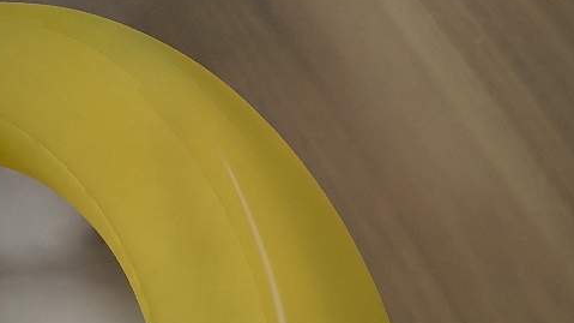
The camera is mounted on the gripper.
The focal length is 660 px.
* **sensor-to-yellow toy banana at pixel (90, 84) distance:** 10.3 centimetres
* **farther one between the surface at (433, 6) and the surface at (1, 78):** the surface at (433, 6)
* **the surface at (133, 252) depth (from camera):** 9.2 centimetres
